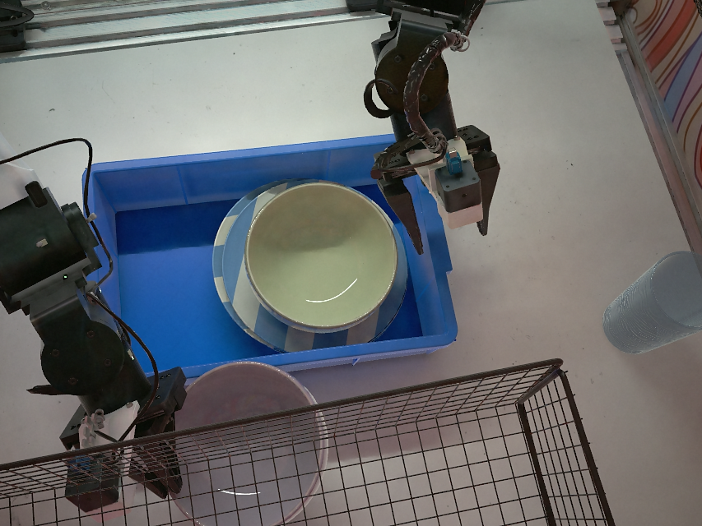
Measured from the camera, the translucent blue-grey container seen at (651, 321) is 79cm away.
The direct distance between the translucent blue-grey container seen at (651, 321) and the black wire basket seen at (552, 372) works out to 42cm.
Looking at the spot at pixel (685, 491) and the black wire basket seen at (552, 372), what sits nearer the lens is the black wire basket seen at (552, 372).
